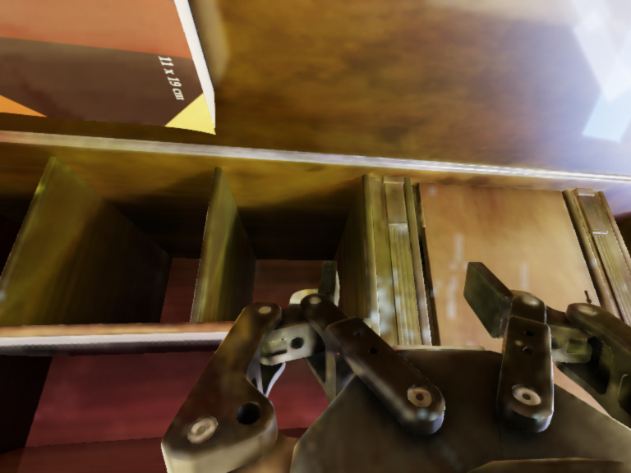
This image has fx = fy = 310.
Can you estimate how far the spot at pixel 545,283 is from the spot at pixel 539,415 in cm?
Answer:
My estimate is 23.4 cm.
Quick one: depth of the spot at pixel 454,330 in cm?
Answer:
Approximately 22.6 cm.
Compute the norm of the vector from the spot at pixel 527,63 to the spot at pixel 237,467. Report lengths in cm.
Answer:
Looks like 22.8 cm.
